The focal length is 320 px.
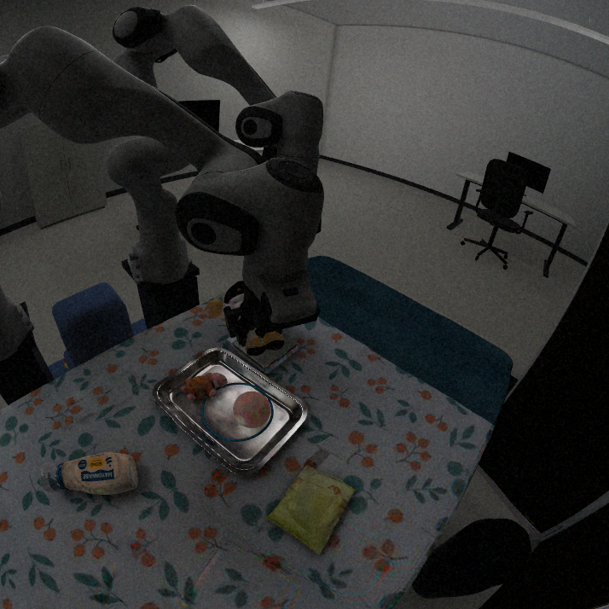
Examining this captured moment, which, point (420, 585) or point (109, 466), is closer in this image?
point (109, 466)

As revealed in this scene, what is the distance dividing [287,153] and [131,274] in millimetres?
567

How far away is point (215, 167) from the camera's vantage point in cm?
37.4

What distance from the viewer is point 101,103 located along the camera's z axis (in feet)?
0.83

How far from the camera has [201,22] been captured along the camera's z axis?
1.525 ft

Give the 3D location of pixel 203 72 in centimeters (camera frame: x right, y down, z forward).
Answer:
(-21.7, -50.5, 54.8)

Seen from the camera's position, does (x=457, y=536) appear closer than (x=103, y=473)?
No

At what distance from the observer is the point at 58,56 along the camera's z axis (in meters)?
0.20

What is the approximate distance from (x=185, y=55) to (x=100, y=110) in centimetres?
40.2

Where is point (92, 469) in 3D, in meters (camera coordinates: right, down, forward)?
(-0.312, 0.244, 0.360)

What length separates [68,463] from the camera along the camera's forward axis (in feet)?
1.16

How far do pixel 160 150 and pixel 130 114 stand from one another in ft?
1.22

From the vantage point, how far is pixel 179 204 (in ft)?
1.14

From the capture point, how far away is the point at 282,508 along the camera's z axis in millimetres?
399

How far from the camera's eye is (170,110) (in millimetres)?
344

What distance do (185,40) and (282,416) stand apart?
780mm

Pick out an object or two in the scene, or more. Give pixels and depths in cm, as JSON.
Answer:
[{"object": "mayonnaise bottle", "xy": [106, 480], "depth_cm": 35.3}, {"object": "silver metal tray", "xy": [250, 459], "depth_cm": 47.0}, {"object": "toy turtle", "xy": [218, 379], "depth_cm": 55.6}, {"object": "green packet", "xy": [321, 501], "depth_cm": 40.7}, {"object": "pink orange ball", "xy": [251, 411], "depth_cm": 48.3}]

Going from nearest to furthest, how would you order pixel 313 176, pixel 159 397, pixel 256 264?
pixel 313 176 < pixel 256 264 < pixel 159 397
